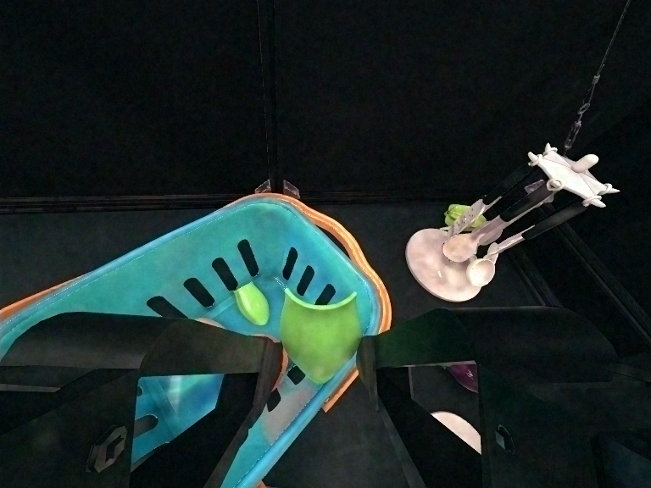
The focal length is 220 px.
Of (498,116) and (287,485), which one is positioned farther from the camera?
(498,116)

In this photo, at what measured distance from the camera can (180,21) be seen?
18.9 cm

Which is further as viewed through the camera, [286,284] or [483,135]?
[483,135]

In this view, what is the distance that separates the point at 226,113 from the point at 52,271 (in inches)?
11.51

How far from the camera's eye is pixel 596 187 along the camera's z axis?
0.661 ft

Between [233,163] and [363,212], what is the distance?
0.763ft

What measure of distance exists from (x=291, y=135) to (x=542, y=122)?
0.414 meters

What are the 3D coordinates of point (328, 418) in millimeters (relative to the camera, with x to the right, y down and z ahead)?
(3, 195, 243)

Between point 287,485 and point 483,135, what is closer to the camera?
point 287,485

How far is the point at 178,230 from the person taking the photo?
18.6 cm

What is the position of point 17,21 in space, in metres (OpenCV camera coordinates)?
(-0.246, -0.178, 0.173)

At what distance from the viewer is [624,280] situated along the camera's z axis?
0.426 m

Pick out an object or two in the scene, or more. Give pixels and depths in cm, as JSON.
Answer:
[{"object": "white utensil", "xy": [469, 217], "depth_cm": 28.6}, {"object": "green curved shell", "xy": [328, 328], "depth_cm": 7.6}, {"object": "toy ladle", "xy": [486, 269], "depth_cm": 31.3}, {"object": "toy serving spoon", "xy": [450, 248], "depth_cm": 31.5}]

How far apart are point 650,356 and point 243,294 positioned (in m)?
0.591

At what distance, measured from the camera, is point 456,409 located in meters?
0.268

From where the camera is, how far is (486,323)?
0.033 metres

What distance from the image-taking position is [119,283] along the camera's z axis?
0.566ft

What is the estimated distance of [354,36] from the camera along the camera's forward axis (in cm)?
21.9
